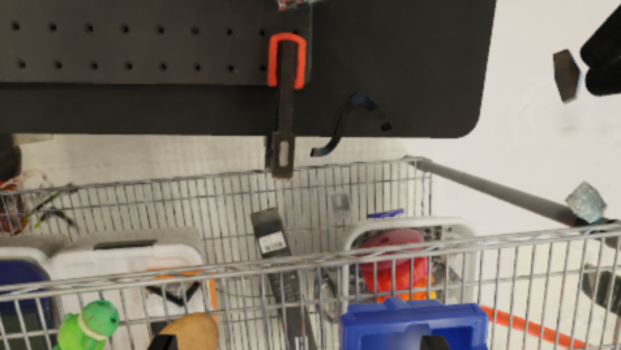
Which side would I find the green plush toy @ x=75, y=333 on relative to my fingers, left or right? To line up with the green plush toy @ x=75, y=333, the gripper must shift left.
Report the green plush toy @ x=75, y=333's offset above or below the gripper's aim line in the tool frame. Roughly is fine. The up/down offset of the green plush toy @ x=75, y=333 from the tool axis, in the gripper's frame, is 14 centimetres down.
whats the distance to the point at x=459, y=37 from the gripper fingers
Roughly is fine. The point at x=459, y=37 is located 31 centimetres from the end effector's fingertips.
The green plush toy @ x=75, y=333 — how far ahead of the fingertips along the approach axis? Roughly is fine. Along the gripper's pointing direction, the green plush toy @ x=75, y=333 lies ahead of the fingertips by 20 centimetres.
